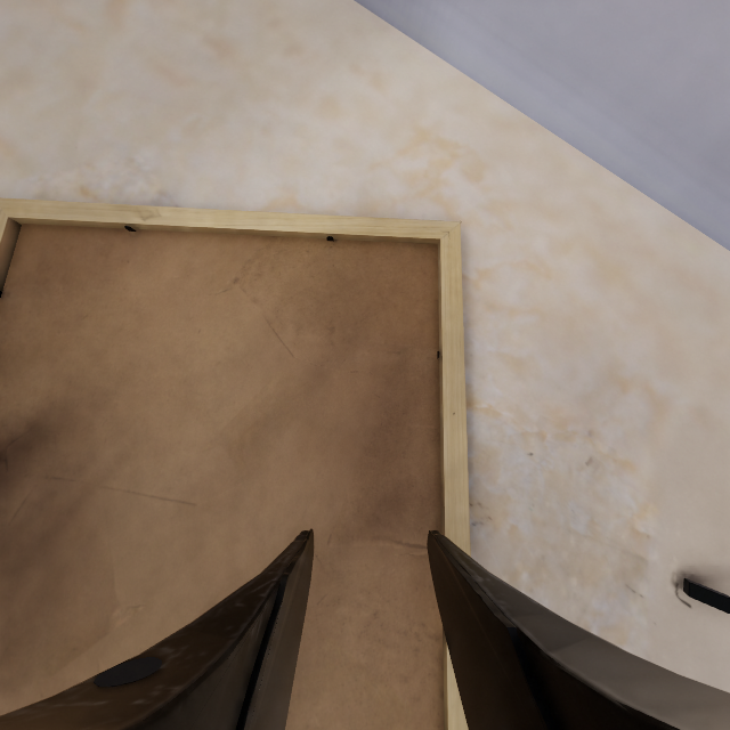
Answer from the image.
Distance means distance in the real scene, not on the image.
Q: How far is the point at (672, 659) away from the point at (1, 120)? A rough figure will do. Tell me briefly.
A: Roughly 64 cm in a straight line.
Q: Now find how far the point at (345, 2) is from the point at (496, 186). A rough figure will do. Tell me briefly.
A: Just about 25 cm.
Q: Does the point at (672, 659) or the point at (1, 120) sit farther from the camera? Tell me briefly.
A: The point at (1, 120) is the more distant one.
